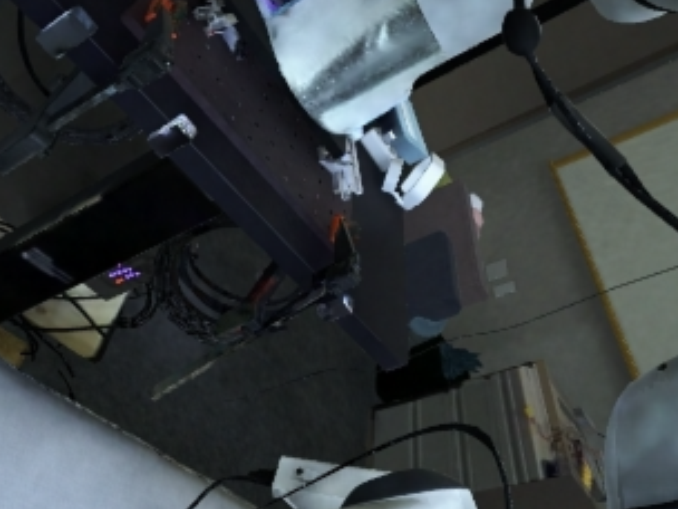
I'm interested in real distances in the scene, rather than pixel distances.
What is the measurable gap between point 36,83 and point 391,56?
592mm

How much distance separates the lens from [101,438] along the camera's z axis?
0.644 m

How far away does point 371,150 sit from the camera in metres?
0.751

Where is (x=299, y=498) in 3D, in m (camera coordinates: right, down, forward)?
(-0.037, 0.246, 0.561)

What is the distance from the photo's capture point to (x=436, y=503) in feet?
1.379

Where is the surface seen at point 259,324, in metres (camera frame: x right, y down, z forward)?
(-0.073, 0.066, 0.523)

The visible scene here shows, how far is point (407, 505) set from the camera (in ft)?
1.374

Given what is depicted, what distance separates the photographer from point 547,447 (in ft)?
5.261

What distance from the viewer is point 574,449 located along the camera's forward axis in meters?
1.591

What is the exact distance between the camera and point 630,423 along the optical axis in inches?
12.17

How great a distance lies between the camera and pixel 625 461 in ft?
0.999

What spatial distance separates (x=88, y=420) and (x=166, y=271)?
0.192 meters

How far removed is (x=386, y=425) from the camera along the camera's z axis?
1970 mm

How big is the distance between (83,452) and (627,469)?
0.547 metres

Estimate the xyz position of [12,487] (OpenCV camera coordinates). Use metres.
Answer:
(-0.303, 0.216, 0.537)

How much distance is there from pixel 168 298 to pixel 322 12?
0.456 m
